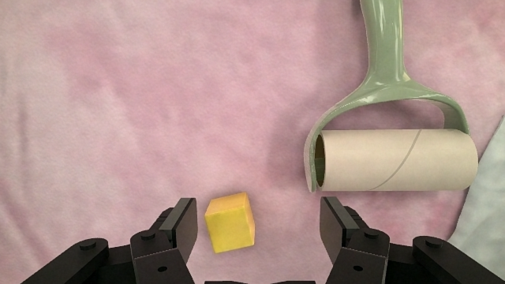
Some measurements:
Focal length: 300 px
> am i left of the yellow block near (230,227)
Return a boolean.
False
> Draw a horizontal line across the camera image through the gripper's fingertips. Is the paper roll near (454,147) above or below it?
Above
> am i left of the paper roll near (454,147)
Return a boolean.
True
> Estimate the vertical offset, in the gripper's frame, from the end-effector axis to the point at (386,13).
10.8 cm up
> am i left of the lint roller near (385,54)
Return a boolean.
True
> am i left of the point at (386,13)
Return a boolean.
True
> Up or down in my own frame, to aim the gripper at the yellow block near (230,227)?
Down
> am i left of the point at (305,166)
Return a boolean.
True
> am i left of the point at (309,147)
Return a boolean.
True
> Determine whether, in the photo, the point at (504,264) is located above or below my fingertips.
Below
